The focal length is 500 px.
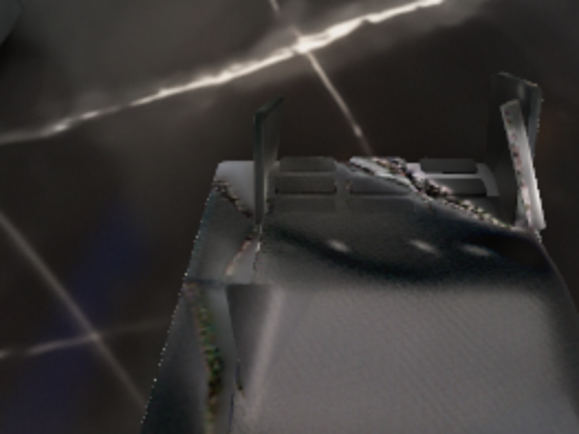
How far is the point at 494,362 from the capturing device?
0.081 m

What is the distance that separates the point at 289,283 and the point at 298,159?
0.175 ft

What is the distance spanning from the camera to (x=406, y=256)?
0.103 meters

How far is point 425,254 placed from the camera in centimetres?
10.3

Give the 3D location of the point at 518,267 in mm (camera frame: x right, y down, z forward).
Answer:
(47, 10, 98)

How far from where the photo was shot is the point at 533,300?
0.090 m

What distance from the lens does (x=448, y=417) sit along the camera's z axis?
74mm

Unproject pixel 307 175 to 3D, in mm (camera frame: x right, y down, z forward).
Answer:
(5, -11, 137)

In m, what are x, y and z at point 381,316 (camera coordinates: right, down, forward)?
(0.017, 0.019, 0.090)

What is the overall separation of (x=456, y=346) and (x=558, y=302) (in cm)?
2.3

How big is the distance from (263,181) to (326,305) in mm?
37

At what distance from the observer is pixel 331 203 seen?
12.3 centimetres

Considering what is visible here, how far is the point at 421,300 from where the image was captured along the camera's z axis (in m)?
0.092

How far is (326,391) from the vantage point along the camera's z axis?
0.079m

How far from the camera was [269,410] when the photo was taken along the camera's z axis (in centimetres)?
7.7

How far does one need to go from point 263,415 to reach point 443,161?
0.298 ft
